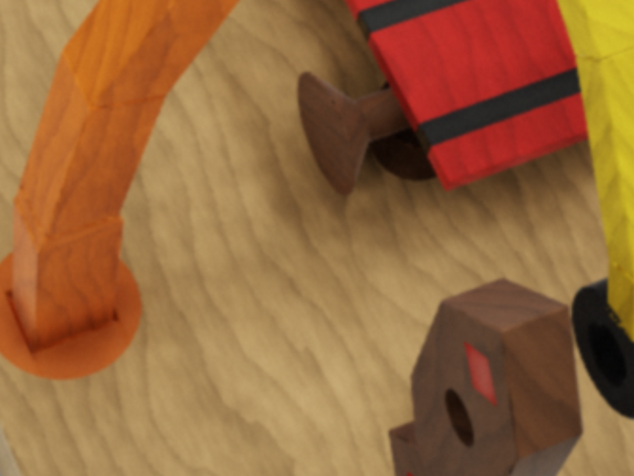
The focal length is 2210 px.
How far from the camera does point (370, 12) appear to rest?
0.401 m

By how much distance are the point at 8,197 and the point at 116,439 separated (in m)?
0.051

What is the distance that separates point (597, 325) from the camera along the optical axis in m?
0.313

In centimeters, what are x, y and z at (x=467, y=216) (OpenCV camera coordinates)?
(2.8, -0.4, 41.3)

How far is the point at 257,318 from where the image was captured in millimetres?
399

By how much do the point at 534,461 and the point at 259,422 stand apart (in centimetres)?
10.6

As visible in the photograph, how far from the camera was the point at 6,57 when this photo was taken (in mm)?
416

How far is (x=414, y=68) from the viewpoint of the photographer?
39.7cm

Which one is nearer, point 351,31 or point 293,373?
point 293,373

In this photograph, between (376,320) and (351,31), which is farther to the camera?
(351,31)

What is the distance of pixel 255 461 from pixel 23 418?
0.134ft

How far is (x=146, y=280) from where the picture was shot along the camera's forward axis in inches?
15.73

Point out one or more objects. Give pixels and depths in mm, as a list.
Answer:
- curved orange beam [83, 127]: 326 mm
- post [478, 435]: 299 mm

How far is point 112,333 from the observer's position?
39.4cm

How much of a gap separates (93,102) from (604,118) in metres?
0.078

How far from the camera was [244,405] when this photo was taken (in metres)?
0.391

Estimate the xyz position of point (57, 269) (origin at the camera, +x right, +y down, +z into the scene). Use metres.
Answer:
(-0.043, 0.005, 0.366)
